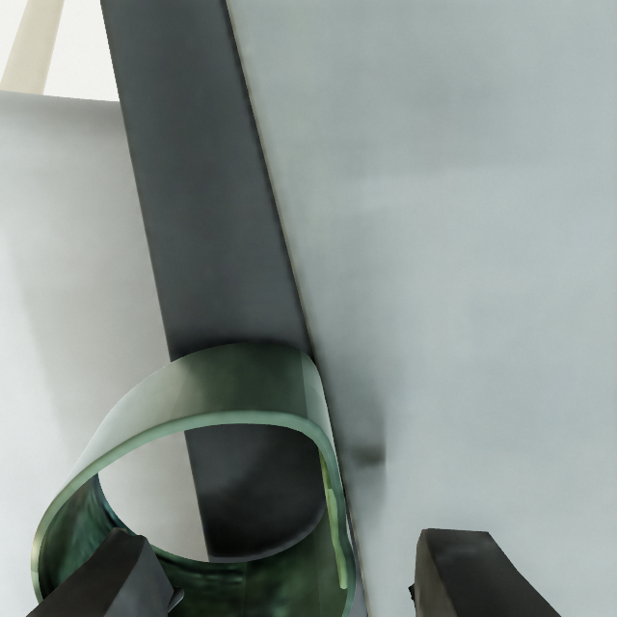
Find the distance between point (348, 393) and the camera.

99 millimetres or so.

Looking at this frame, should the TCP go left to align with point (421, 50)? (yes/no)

No.

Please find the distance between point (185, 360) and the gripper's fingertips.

29 millimetres away.

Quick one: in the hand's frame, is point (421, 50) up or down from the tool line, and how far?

Looks like 62 millimetres up.

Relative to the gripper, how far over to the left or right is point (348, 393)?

About 7 millimetres right.

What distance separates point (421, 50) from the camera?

About 80 millimetres from the camera.

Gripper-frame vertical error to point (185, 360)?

Move the gripper 22 millimetres up.

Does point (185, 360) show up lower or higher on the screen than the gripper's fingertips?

In the photo, point (185, 360) appears higher than the gripper's fingertips.

